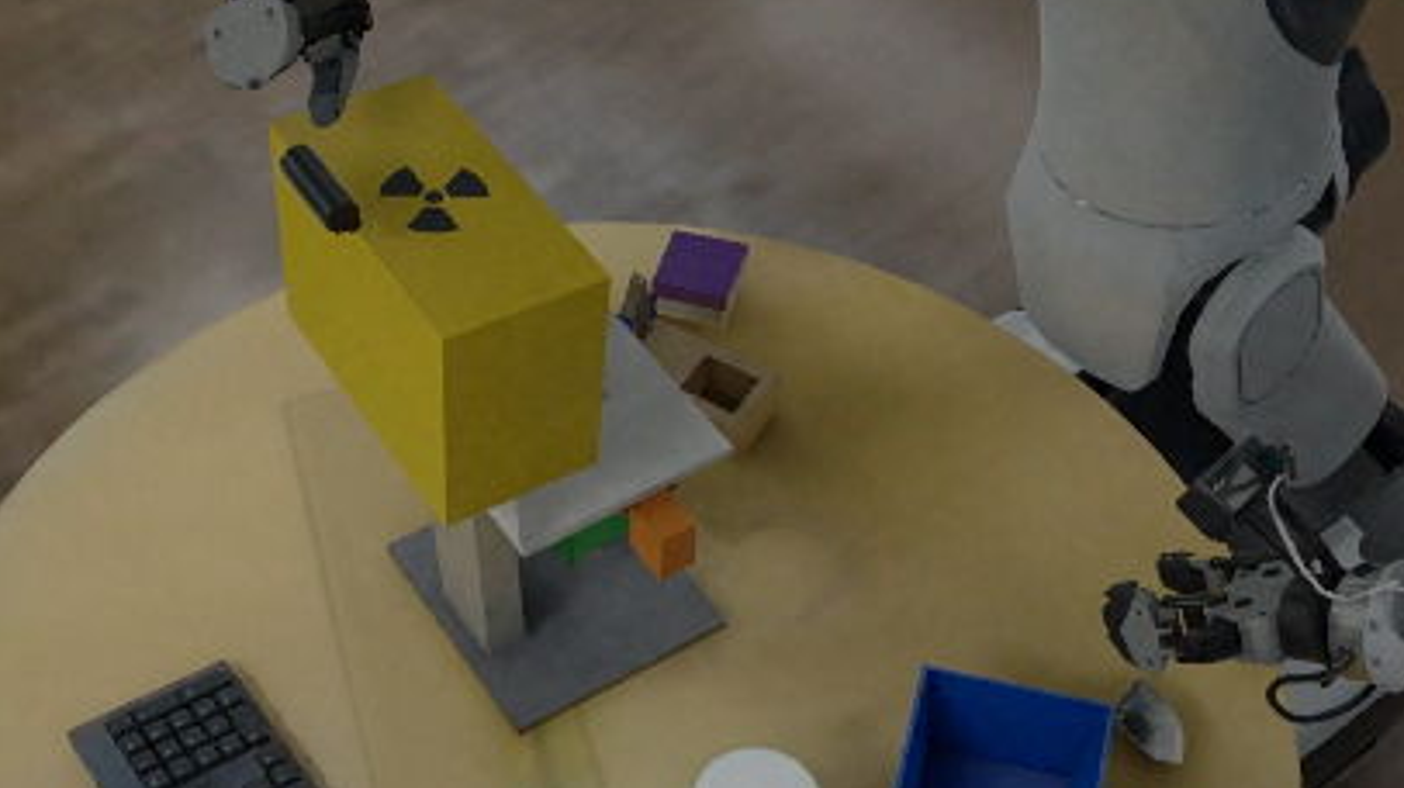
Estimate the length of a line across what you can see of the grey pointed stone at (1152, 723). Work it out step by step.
Actual span ~ 6.1 cm
Edges: (1123, 694), (1182, 753)
Span in the image = sqrt((1182 - 1123)**2 + (753 - 694)**2) = 83 px
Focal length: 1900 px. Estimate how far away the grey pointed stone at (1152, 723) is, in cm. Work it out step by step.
Depth = focal length * actual span / span in the image = 1900 * 6.1 / 83 = 139.6 cm
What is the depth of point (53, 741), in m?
1.368
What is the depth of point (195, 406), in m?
1.555
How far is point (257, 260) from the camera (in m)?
2.728
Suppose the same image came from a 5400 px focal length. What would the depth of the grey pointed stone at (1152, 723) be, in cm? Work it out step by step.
Depth = focal length * actual span / span in the image = 5400 * 6.1 / 83 = 396.9 cm
